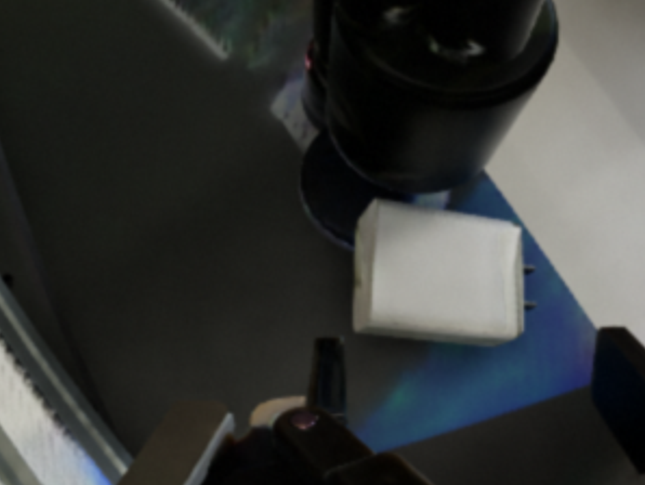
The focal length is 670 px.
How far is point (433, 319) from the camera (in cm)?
19.0
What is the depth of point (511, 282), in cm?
20.0
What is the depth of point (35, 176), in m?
0.231
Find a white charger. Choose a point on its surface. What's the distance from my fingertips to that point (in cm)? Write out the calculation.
Where the fingertips would meet: at (467, 358), depth ≈ 17.3 cm
White charger: at (403, 265), depth ≈ 19.2 cm
Forward = object depth - fingertip depth = 19.2 - 17.3 = 1.9 cm
Right of the fingertips ≈ -1.6 cm
Down from the fingertips ≈ -2.4 cm
Total distance = √(forward² + right² + down²) = √(1.9² + (-1.6)² + (-2.4)²) = 3.5 cm
